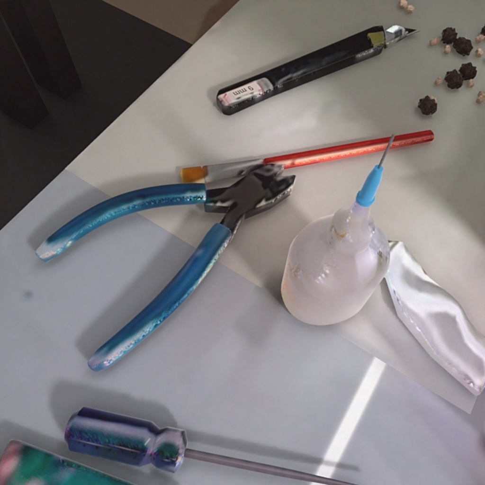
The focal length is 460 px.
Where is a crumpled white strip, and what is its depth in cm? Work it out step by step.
Location: (409, 289)
Opposite edges: (412, 334), (456, 299)
Size in pixels = sqrt((456 - 412)^2 + (334 - 299)^2) = 56 px
True size: about 2.6 cm
Distance = focal length * true size / size in pixels = 460 * 2.6 / 56 = 21.4 cm
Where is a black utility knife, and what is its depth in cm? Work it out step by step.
Location: (299, 69)
Opposite edges: (312, 52), (322, 77)
Size in pixels = sqrt((322 - 312)^2 + (77 - 52)^2) = 27 px
True size: about 1.7 cm
Distance = focal length * true size / size in pixels = 460 * 1.7 / 27 = 29.0 cm
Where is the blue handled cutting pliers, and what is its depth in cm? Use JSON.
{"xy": [259, 197], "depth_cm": 23.6}
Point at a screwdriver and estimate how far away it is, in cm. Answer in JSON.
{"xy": [108, 429], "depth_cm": 17.9}
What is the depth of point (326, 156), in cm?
25.6
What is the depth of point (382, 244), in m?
0.181
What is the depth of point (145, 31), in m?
1.038
